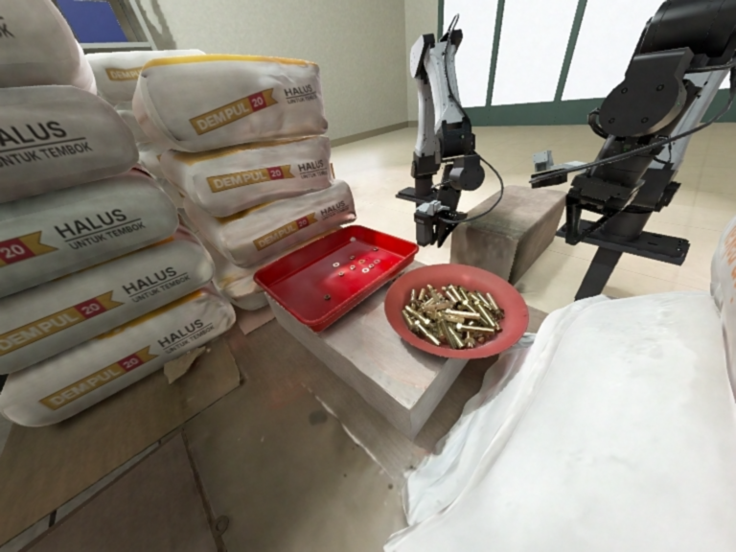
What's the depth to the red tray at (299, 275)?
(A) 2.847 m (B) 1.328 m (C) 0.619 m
C
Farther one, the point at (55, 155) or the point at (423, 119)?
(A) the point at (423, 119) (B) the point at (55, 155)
A
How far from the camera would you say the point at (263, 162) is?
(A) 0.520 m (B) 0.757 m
A
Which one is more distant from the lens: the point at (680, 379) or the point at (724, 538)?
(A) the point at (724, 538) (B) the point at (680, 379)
B
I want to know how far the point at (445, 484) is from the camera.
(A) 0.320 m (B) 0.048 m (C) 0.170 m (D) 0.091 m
A
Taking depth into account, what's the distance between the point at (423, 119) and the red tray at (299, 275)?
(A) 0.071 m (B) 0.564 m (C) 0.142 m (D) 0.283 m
B
